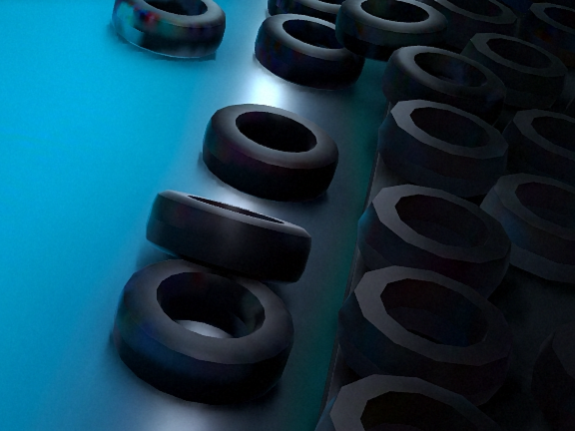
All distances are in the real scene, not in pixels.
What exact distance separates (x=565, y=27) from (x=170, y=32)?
0.467 feet

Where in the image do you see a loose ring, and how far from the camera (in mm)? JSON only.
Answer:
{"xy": [301, 153], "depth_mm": 309}

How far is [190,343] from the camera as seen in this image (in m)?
0.23

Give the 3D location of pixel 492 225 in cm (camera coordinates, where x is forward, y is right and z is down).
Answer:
(26.9, 4.6, 0.2)

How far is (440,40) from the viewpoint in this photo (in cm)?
37.9

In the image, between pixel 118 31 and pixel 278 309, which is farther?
pixel 118 31

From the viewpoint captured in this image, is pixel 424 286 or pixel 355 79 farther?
pixel 355 79

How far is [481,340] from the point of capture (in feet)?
0.76

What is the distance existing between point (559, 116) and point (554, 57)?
0.05 metres

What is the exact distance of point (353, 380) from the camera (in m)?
0.23

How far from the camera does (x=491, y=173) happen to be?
30.5 cm

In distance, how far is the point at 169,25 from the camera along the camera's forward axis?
365 mm

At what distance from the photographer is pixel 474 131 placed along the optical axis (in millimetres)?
319

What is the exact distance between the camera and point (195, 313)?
0.25m

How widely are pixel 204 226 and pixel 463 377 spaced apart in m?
0.06

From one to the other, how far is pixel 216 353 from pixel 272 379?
15 millimetres

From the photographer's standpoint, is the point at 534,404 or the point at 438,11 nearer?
the point at 534,404

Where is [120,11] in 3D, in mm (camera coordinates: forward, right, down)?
(371, -52, -63)

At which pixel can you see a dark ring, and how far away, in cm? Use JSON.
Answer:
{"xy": [559, 246], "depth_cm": 27.4}
